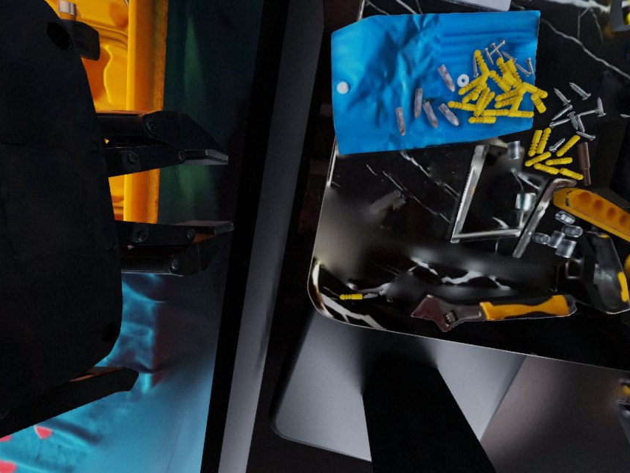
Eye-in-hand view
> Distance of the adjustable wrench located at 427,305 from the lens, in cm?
25.1 centimetres.
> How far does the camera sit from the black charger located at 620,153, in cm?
20.1 centimetres.
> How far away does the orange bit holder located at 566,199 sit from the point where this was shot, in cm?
21.9 centimetres.
